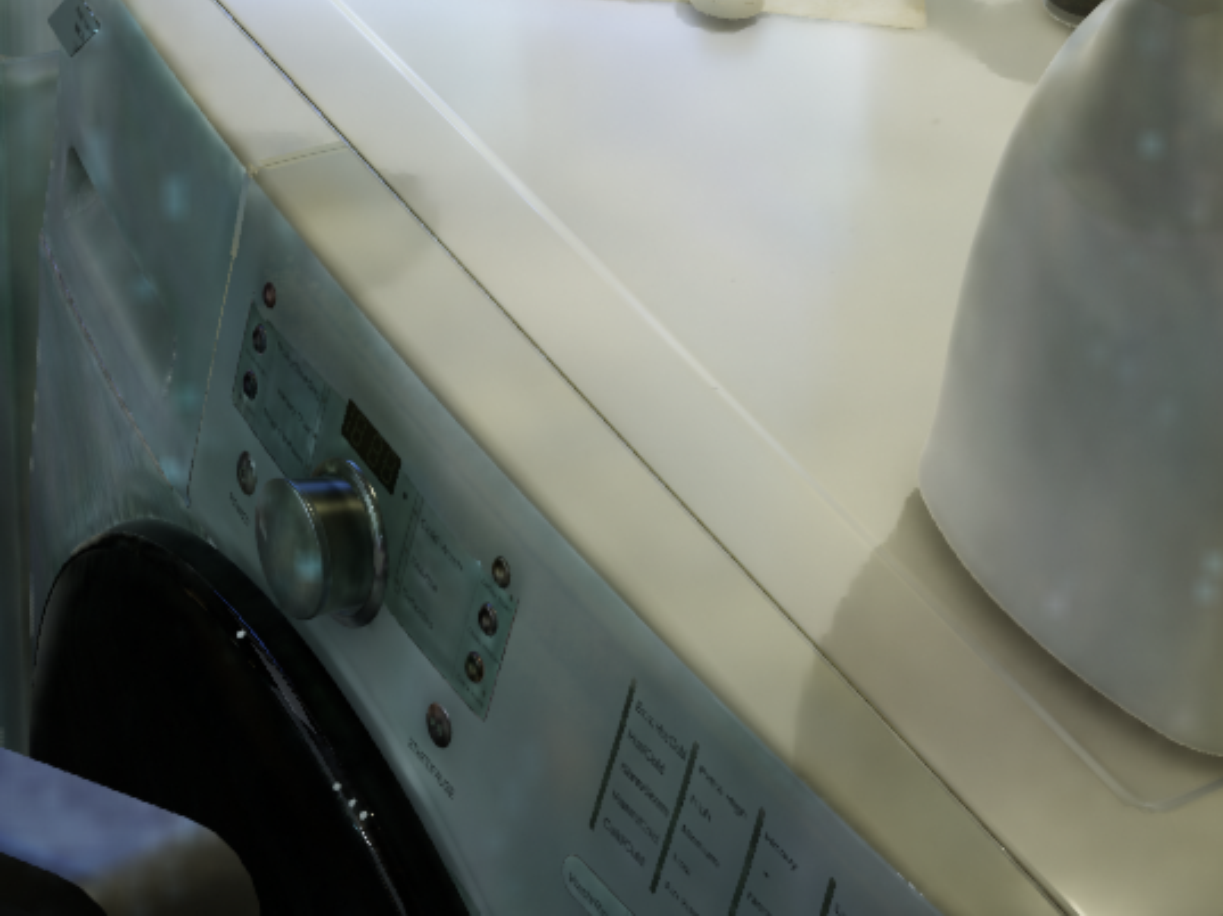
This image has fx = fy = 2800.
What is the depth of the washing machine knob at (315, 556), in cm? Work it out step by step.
Physical size ≈ 4.9 cm
Endpoints: (310, 476), (319, 614)
Size in pixels = sqrt((319 - 310)^2 + (614 - 476)^2) = 138 px
Depth = focal length * physical size / size in pixels = 2800 * 4.9 / 138 = 99.4 cm
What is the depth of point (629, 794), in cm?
87.7
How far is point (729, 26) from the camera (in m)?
1.18
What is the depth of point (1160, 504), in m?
0.81
